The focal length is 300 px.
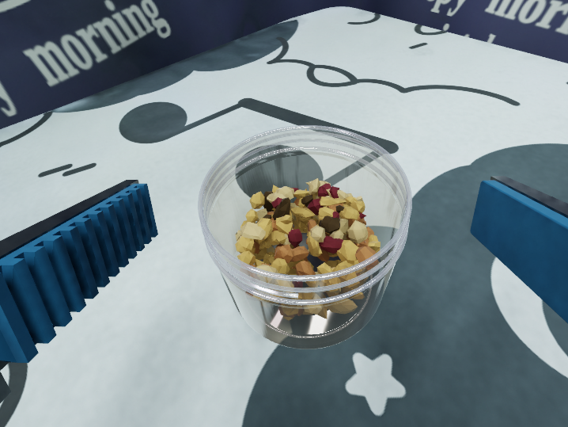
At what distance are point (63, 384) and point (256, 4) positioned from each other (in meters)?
0.44

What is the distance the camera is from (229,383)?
132 mm

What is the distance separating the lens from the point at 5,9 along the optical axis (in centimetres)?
23.5

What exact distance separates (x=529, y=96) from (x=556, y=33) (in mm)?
98

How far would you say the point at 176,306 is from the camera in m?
0.16

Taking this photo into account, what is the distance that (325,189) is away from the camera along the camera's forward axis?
5.81 inches

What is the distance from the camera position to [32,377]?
0.14 m

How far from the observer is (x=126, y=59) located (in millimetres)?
327

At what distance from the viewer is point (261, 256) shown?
0.15 metres

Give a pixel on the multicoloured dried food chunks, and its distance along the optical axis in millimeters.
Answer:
[323, 243], 132 millimeters

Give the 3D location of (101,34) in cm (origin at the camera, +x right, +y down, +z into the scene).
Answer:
(-17.4, -17.1, 29.4)

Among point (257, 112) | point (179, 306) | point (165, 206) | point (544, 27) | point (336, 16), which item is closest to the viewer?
point (179, 306)

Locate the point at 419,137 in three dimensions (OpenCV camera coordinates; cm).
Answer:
(10.4, -5.8, 23.0)

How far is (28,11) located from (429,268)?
346mm

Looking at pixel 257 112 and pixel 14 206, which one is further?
pixel 257 112

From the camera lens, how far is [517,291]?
0.15 m

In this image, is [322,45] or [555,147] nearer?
[555,147]

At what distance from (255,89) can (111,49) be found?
152mm
